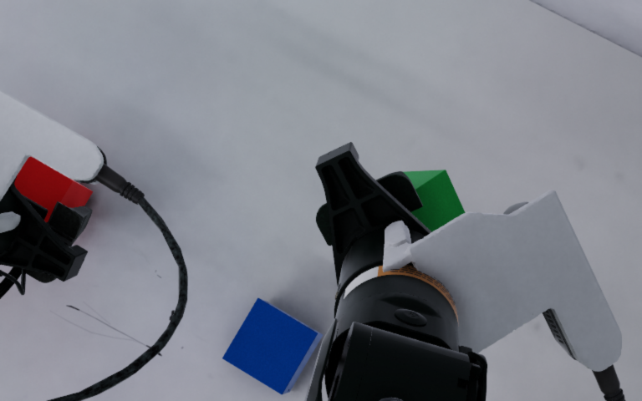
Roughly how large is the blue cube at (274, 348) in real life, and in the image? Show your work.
True size ≈ 5.7 cm
Endpoints: (239, 327), (305, 366)
Apparent size = √((305 − 239)² + (366 − 327)²) = 77 px
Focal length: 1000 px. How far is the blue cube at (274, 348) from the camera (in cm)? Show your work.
Depth = focal length × true size ÷ apparent size = 1000 × 5.7 ÷ 77 = 74.0 cm
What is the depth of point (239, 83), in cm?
77.8
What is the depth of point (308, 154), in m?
0.77
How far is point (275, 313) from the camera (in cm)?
69.7
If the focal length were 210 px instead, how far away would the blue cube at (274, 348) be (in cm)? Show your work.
Depth = focal length × true size ÷ apparent size = 210 × 5.7 ÷ 77 = 15.5 cm
